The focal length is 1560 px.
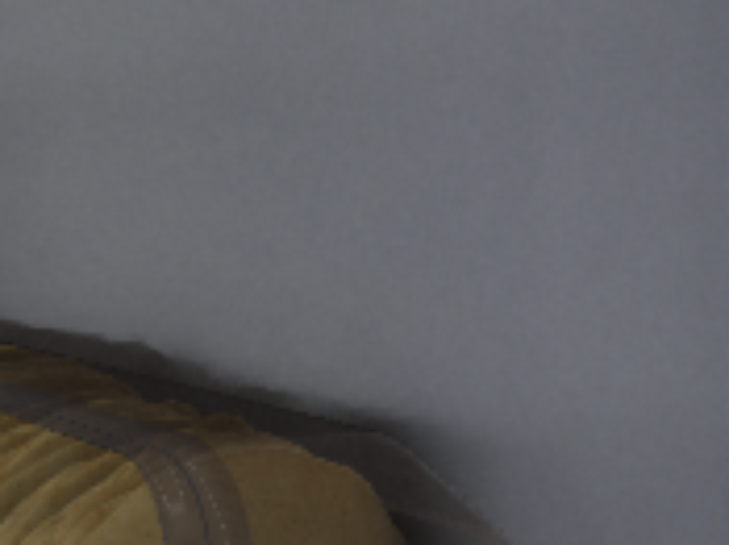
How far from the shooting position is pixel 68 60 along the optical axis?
0.240 m

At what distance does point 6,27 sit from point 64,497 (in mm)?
120

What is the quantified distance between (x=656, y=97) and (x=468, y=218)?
0.028 meters

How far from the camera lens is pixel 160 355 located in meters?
0.222

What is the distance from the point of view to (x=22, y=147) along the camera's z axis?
25.7cm

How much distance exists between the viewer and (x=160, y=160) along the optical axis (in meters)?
0.218

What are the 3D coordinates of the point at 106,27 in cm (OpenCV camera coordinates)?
(-3.8, -3.6, 22.8)

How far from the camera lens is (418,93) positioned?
0.554 feet

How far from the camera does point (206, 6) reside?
20.4 centimetres

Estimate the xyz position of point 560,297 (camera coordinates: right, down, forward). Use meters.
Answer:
(0.019, 0.002, 0.153)

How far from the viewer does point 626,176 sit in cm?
14.5

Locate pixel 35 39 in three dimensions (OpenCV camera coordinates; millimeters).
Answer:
(-53, -37, 249)

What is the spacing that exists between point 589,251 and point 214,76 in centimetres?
7.2

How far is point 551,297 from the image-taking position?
15.4cm

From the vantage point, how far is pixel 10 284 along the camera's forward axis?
26.5 centimetres
